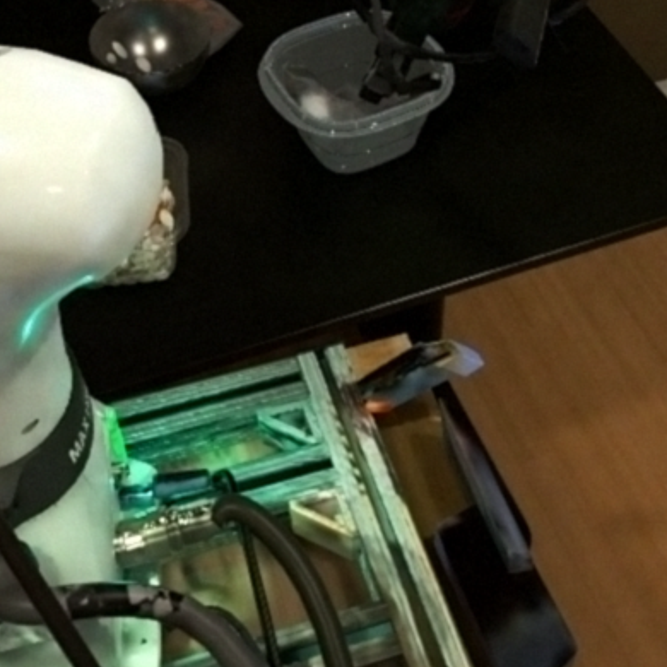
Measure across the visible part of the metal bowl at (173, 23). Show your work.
Real size ≈ 12.5 cm
Opposite edges: (91, 47), (210, 47)
Size in the image = 210 - 91 = 119 px
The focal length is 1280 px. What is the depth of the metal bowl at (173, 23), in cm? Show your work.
Depth = focal length · real size / size in the image = 1280 · 12.5 / 119 = 134.5 cm
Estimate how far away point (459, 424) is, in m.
0.895
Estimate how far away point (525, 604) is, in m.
0.813
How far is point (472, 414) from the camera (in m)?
1.881
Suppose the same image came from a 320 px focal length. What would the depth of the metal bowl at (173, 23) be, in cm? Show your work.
Depth = focal length · real size / size in the image = 320 · 12.5 / 119 = 33.6 cm
